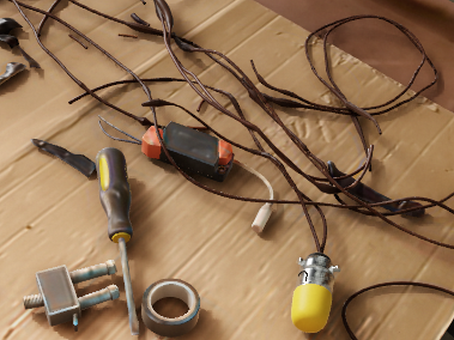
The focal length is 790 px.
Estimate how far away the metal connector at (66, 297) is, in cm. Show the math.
Actual span ≈ 6.6 cm
Endpoints: (23, 303), (119, 292)
Apparent span = √((119 − 23)² + (303 − 292)²) = 97 px
Depth = focal length × actual span / apparent span = 790 × 6.6 / 97 = 53.8 cm
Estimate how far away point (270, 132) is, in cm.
73.6
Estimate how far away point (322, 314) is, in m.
0.59
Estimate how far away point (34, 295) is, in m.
0.58
